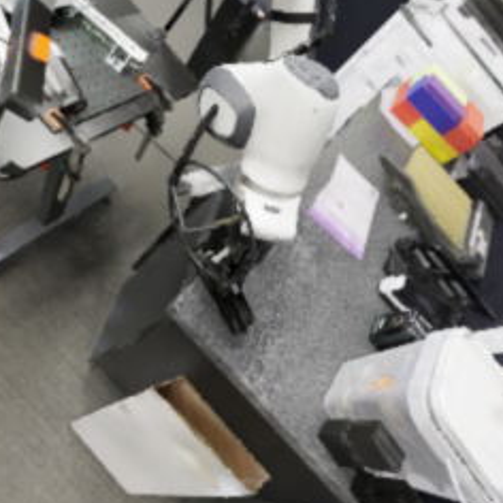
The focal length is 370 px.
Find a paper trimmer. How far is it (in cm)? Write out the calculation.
Pixel: (429, 209)
Opposite edges: (379, 154), (488, 255)
Apparent size = sqrt((488 - 379)^2 + (255 - 154)^2) = 149 px
Physical size: about 45.0 cm
Depth = focal length * physical size / apparent size = 370 * 45.0 / 149 = 111.7 cm
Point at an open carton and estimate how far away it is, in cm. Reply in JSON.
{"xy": [177, 437], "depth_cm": 83.1}
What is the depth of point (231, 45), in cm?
197.9
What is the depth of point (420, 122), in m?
1.31
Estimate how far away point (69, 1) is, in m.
0.83
